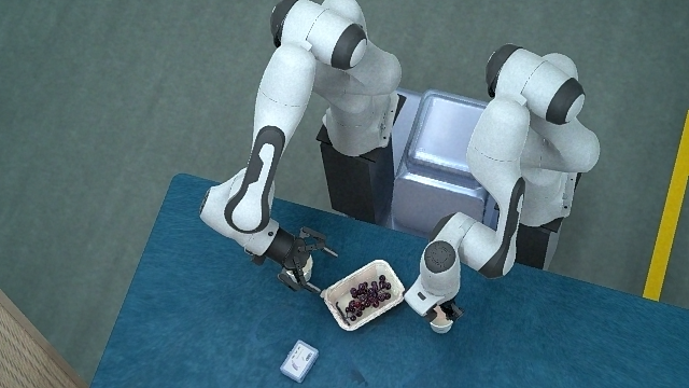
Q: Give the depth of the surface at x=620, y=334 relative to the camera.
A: About 3.26 m.
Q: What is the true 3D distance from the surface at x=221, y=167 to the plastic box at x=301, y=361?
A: About 1.22 m.
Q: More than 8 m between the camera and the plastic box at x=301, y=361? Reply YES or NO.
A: NO.
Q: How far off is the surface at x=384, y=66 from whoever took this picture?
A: About 3.15 m.
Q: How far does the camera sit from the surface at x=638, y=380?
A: About 3.21 m.
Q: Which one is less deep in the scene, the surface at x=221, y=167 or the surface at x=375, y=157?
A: The surface at x=375, y=157.
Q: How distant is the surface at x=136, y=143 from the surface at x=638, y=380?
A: About 1.92 m.
